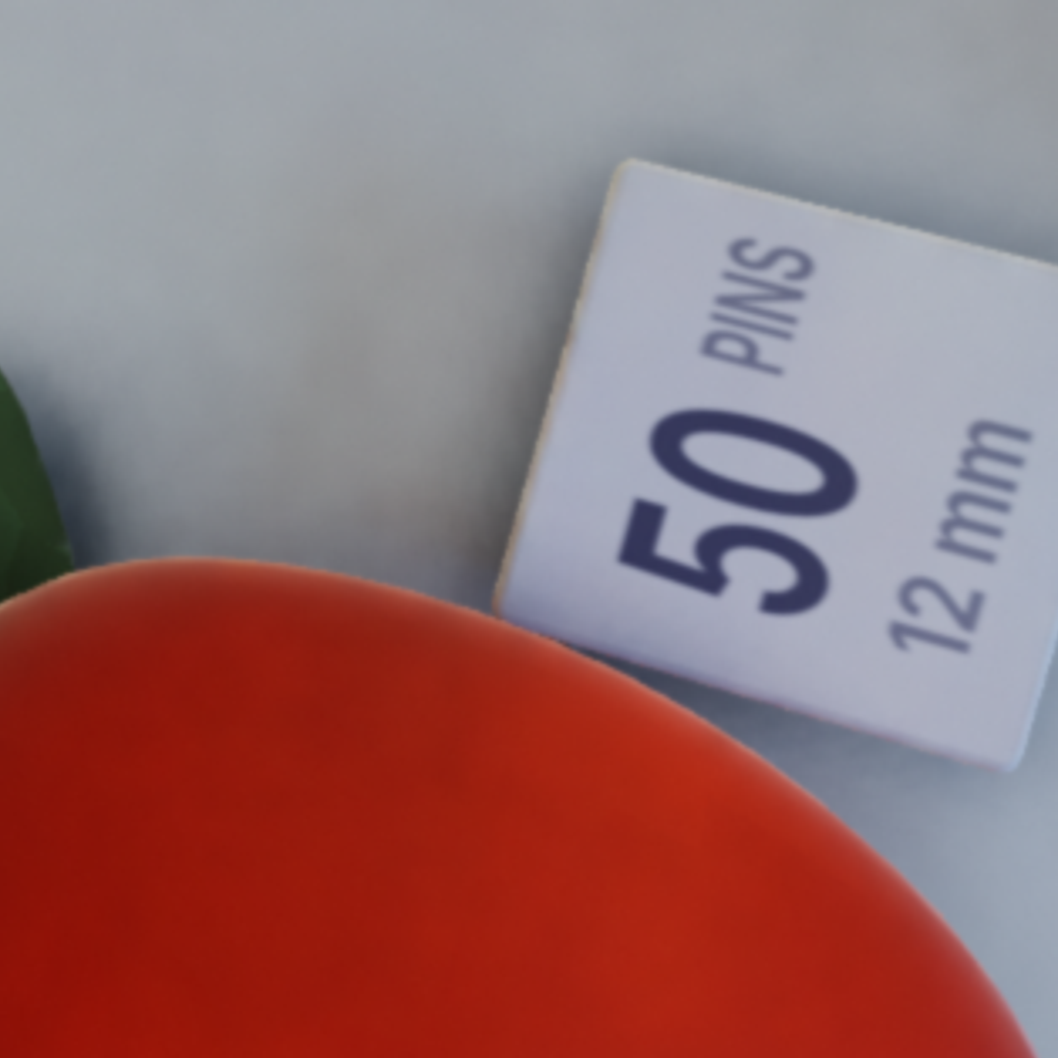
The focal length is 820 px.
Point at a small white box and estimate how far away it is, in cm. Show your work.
Pixel: (894, 574)
Edge pixels: (754, 696), (889, 222)
Apparent size = √((889 − 754)² + (696 − 222)²) = 493 px
Actual size ≈ 4.4 cm
Depth = focal length × actual size / apparent size = 820 × 4.4 / 493 = 7.3 cm
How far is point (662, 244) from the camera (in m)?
0.075
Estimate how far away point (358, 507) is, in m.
0.104
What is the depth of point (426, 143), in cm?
10.4
